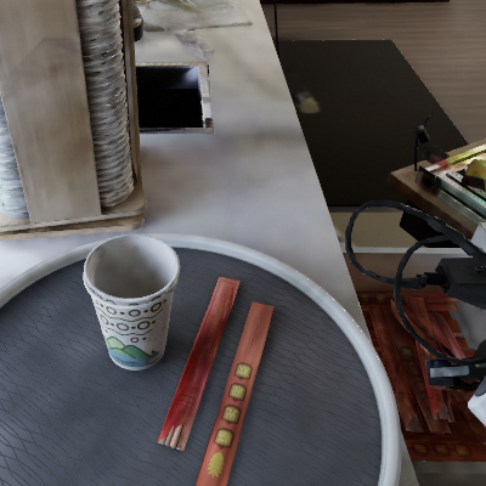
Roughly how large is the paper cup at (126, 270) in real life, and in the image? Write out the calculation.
Actual size ~ 8.6 cm
Endpoints: (84, 270), (179, 270)
Size in pixels = 179 - 84 = 95 px
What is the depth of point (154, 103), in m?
1.388
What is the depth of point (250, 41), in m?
1.248
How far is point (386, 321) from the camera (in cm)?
80.9
